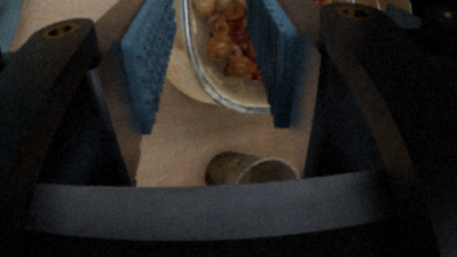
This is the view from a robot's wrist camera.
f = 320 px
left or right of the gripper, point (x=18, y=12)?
left
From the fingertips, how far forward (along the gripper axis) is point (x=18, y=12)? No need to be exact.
about 13 centimeters
